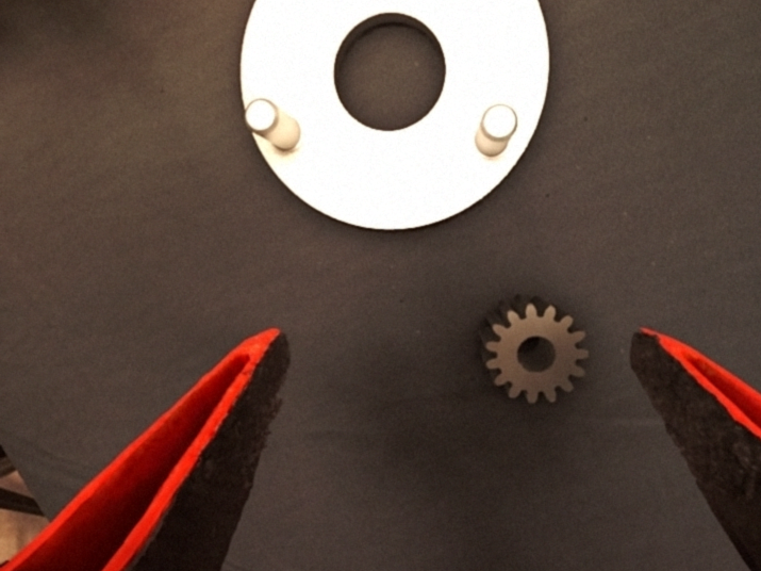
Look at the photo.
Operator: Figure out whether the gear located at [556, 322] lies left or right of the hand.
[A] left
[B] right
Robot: B
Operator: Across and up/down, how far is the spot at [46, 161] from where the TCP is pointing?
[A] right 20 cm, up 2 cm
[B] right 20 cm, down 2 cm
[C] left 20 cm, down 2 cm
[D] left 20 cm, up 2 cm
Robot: D
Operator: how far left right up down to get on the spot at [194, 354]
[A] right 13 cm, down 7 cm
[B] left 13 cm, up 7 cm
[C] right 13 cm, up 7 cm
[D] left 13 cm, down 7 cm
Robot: D
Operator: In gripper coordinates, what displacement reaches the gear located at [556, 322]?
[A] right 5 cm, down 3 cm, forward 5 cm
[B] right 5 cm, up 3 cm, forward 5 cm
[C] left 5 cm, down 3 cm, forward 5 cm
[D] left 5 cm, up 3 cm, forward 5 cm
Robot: A
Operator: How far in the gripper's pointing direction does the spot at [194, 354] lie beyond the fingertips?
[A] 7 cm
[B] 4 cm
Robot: A
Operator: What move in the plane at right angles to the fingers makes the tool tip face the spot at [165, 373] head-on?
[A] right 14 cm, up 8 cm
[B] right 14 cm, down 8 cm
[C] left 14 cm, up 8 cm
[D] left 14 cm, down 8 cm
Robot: D
